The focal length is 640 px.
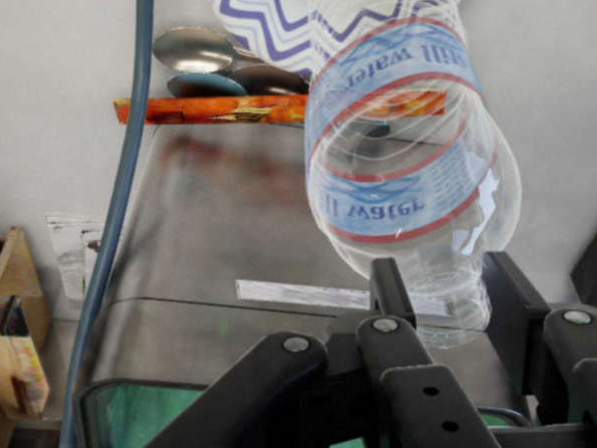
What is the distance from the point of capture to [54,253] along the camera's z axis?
55.5 centimetres

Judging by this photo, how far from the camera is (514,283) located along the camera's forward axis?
5.91 inches

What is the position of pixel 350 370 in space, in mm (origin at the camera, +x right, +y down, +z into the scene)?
(10, 28, 123)

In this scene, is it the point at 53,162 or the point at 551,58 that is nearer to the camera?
the point at 551,58

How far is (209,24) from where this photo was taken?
40.3 cm

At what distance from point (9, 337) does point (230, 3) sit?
0.899 feet

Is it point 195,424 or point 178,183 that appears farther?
point 178,183

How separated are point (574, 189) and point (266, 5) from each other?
28.4 centimetres

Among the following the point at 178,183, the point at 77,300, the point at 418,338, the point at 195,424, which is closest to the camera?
the point at 195,424

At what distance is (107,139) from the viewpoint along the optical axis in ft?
1.534

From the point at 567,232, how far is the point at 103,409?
39.0 centimetres

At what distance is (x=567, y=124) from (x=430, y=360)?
0.391 meters

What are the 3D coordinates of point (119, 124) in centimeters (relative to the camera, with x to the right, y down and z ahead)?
(-12.7, -7.1, 45.8)

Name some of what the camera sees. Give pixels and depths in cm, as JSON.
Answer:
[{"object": "clear plastic water bottle", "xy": [410, 110], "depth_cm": 18.1}, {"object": "orange packet", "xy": [276, 108], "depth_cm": 41.1}]

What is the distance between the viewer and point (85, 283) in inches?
22.88

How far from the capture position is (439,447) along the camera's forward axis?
8.6 centimetres

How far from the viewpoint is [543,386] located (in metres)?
0.133

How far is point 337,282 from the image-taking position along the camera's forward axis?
14.12 inches
